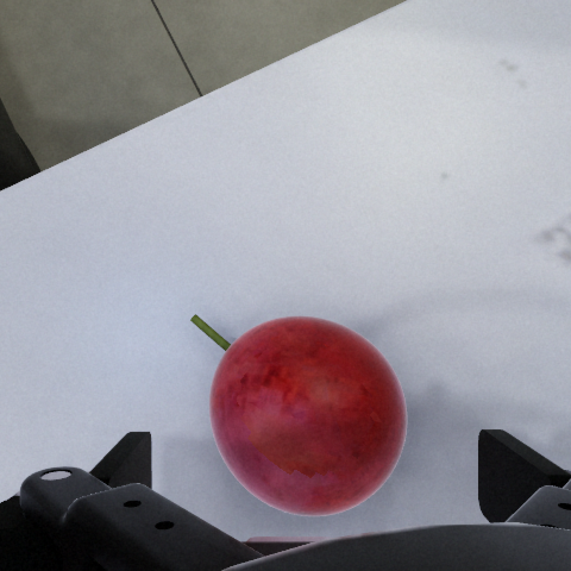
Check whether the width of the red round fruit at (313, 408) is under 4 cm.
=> No
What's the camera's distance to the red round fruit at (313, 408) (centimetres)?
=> I'd say 15.1 cm.
